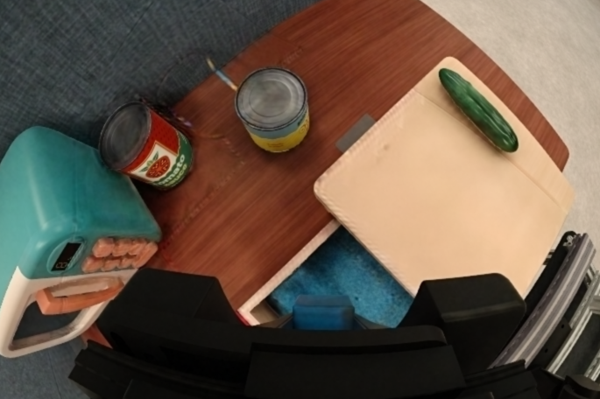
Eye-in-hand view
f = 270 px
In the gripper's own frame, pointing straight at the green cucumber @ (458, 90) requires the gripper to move up.
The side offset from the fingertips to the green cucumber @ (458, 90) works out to 0.087 m to the right.
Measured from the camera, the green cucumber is 0.154 m away.
